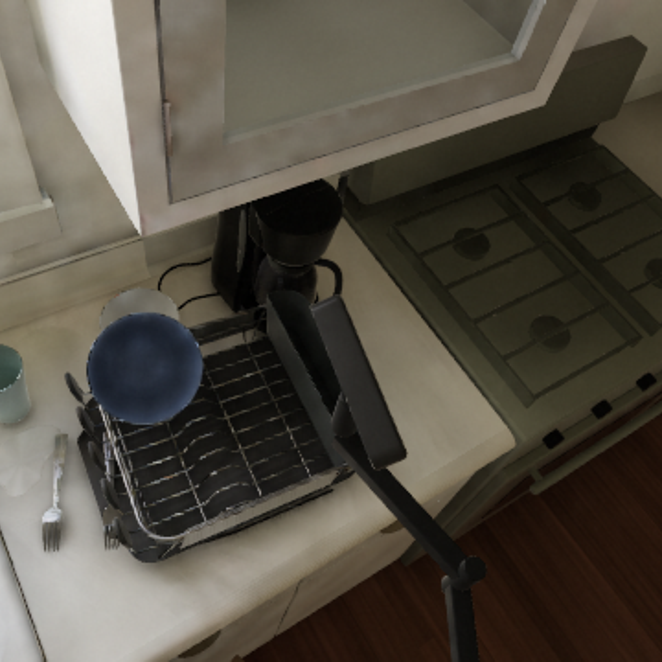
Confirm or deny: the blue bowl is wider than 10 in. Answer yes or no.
no
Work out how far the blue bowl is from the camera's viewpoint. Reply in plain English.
Around 40.9 in.
